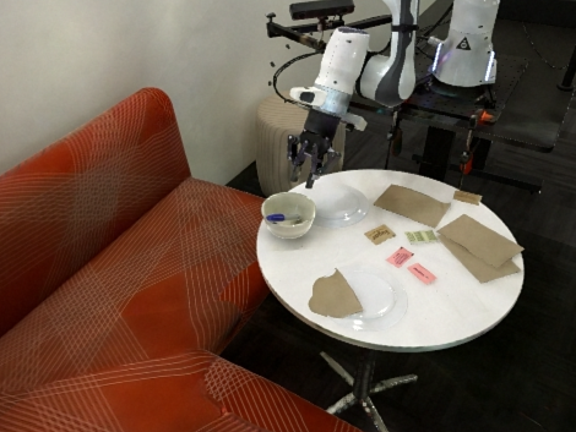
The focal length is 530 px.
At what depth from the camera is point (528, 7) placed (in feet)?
6.56

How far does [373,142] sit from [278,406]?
2046 millimetres

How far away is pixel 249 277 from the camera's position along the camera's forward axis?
1.56 m

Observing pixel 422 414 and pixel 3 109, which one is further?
pixel 422 414

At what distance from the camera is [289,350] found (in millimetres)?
1907

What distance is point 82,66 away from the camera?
63.23 inches

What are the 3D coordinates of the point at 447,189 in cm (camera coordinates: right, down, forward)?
(42.0, -7.0, 143.7)

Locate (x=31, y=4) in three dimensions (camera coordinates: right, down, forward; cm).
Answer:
(-68.6, -56.6, 139.8)

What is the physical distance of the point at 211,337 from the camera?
140.2 centimetres

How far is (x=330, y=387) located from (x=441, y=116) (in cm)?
94.3

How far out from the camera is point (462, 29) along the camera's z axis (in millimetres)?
1449

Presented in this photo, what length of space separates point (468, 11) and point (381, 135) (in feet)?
5.45

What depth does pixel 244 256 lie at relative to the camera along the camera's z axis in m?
1.62

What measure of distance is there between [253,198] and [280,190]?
2.144 ft

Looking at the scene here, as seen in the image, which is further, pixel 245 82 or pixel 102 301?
pixel 245 82

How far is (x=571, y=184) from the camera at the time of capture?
2701 millimetres

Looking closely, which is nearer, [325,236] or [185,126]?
[325,236]

